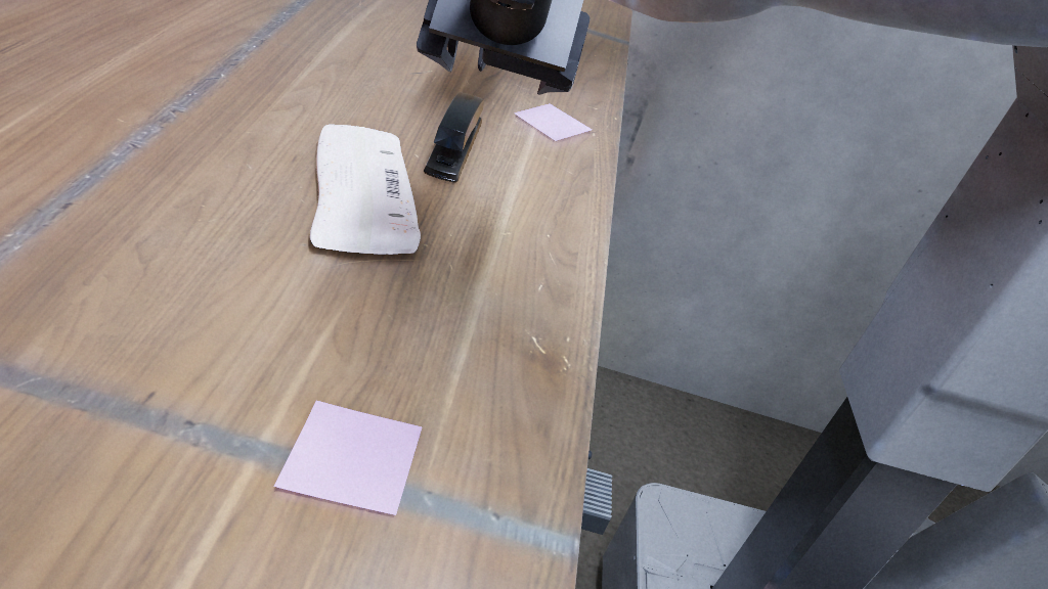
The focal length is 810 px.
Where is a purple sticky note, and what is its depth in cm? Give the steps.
Position in the image: (378, 459)
Opposite edges: (295, 443), (408, 471)
Size in pixels = √((408 - 295)² + (471 - 443)²) = 116 px
Actual size ≈ 7.6 cm
Distance = focal length · actual size / size in pixels = 810 · 7.6 / 116 = 53.1 cm
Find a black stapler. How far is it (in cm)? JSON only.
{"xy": [460, 120], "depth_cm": 85.4}
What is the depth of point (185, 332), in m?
0.593
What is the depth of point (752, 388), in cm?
204.5
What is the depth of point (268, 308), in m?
0.636
